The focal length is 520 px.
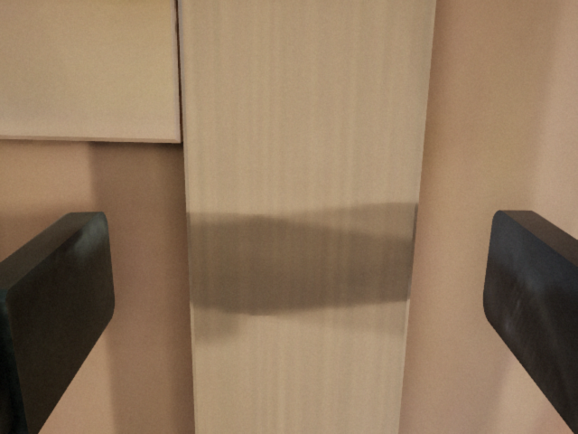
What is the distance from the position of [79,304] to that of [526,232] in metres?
0.073

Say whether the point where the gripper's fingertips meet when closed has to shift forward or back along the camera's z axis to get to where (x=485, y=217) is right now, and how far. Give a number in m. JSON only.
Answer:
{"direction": "forward", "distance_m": 0.019}

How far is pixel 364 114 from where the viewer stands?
102 mm

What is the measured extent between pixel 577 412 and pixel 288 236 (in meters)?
0.059

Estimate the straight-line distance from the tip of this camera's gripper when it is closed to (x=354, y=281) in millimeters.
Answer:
14

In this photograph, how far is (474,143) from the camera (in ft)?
0.401

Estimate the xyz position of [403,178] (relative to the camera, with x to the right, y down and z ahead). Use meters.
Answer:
(0.023, -0.008, 0.105)

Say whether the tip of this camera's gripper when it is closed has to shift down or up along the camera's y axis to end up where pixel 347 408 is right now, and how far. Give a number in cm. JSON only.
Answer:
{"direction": "down", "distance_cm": 3.7}

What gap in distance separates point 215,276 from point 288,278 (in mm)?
15

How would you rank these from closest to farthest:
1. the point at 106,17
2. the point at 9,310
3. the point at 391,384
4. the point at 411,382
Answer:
the point at 9,310
the point at 106,17
the point at 391,384
the point at 411,382

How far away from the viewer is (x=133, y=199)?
0.125 m

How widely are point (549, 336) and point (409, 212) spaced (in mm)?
38

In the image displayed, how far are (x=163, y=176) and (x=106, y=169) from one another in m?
0.013

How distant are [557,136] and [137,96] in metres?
0.095

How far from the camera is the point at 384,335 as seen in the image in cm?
11.5

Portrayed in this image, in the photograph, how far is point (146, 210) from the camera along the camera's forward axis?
0.412ft

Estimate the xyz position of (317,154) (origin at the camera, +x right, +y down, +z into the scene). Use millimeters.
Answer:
(6, -12, 104)

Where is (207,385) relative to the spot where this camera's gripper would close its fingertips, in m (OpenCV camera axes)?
(-0.021, 0.031, 0.010)

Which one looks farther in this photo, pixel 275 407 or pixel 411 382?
pixel 411 382

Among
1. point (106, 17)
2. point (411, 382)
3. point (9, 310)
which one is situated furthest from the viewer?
point (411, 382)

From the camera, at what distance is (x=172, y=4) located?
0.096 metres

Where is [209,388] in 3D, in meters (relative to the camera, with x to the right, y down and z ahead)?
(-0.018, 0.039, 0.118)

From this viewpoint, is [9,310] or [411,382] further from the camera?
[411,382]

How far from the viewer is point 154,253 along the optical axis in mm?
129

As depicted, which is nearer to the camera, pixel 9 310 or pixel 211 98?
pixel 9 310

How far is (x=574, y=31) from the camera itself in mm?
116

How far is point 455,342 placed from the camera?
0.137 m
